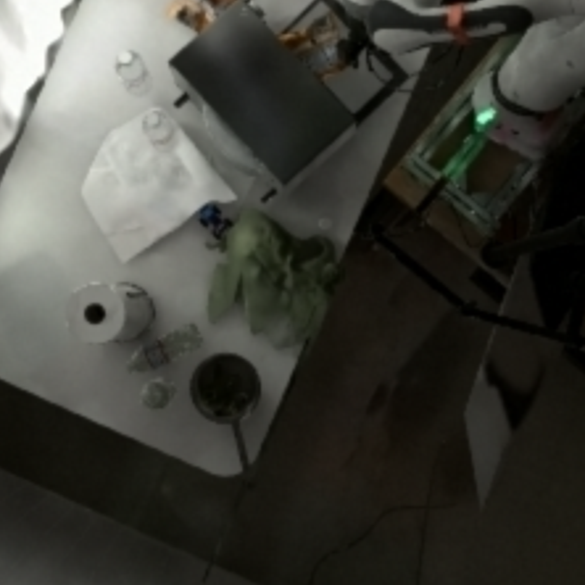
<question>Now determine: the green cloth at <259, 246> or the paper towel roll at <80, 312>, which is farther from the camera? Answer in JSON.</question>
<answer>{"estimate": "green cloth"}</answer>
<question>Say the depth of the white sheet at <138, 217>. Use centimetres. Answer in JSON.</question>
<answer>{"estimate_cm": 176}</answer>
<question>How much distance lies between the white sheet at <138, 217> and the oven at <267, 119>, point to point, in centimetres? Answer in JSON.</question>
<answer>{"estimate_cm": 39}</answer>
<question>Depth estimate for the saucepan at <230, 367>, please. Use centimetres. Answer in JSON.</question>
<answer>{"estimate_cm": 177}</answer>
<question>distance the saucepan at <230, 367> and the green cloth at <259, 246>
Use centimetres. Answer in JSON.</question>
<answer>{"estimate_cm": 28}</answer>
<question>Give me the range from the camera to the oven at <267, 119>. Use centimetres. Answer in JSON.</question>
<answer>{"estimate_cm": 159}</answer>
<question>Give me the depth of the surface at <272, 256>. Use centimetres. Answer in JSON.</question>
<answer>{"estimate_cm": 174}</answer>
